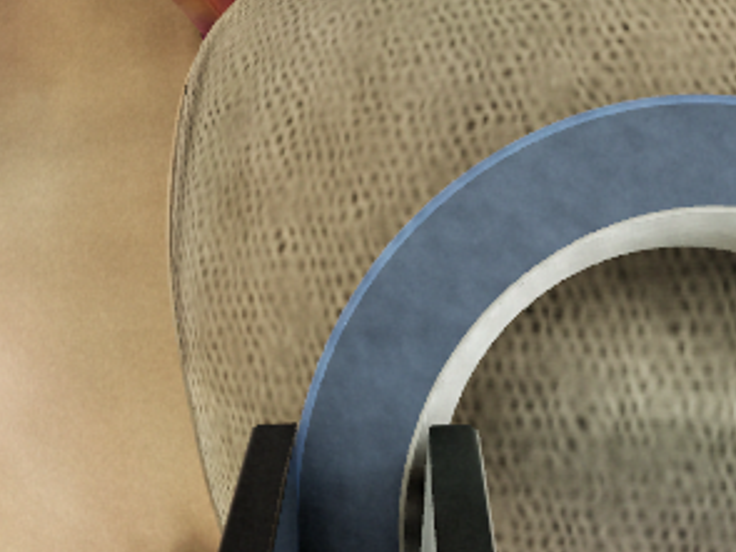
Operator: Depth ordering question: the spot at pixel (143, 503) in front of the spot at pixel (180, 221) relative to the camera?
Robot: no
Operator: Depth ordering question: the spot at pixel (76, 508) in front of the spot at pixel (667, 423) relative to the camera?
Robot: no
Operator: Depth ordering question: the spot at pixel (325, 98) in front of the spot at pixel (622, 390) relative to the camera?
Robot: no
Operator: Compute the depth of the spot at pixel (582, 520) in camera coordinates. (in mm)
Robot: 114 mm
